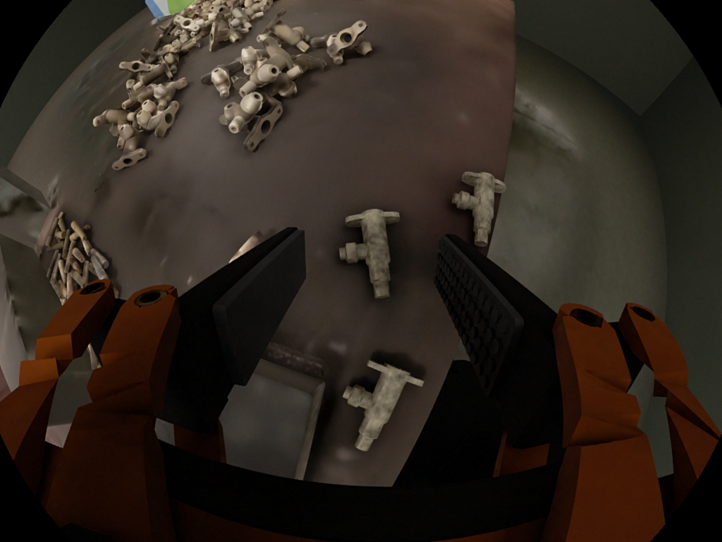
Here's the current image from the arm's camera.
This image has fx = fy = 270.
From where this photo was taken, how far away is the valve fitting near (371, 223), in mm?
~152 millimeters

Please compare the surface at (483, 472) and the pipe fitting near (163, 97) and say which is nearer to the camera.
the pipe fitting near (163, 97)

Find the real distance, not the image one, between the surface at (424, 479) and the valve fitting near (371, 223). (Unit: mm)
~565 millimeters

